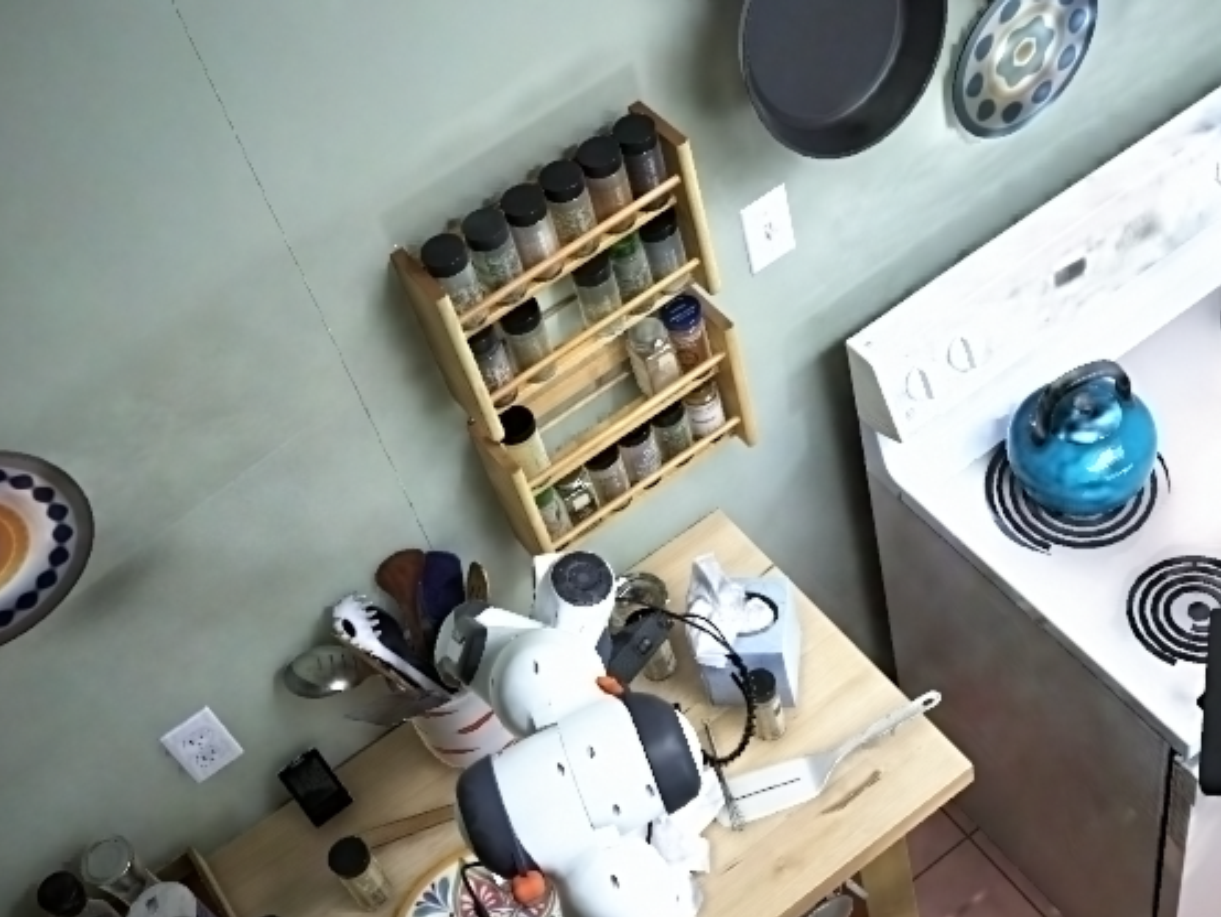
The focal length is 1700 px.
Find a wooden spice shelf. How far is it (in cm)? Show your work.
Position in the image: (704, 265)
Endpoints: (432, 354), (698, 189)
Apparent span = sqrt((698 - 432)^2 + (354 - 189)^2) = 313 px
True span: about 33.9 cm
Depth = focal length * true span / apparent span = 1700 * 33.9 / 313 = 184.1 cm
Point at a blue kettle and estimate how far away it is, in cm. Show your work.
Position in the image: (1100, 488)
Endpoints: (1016, 477), (1150, 410)
Apparent span = sqrt((1150 - 1016)^2 + (477 - 410)^2) = 150 px
True span: about 19.6 cm
Depth = focal length * true span / apparent span = 1700 * 19.6 / 150 = 222.1 cm
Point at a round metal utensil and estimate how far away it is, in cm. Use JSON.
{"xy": [338, 666], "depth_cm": 203.3}
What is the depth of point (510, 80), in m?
1.718
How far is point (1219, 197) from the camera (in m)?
2.380
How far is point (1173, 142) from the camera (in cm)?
232.7
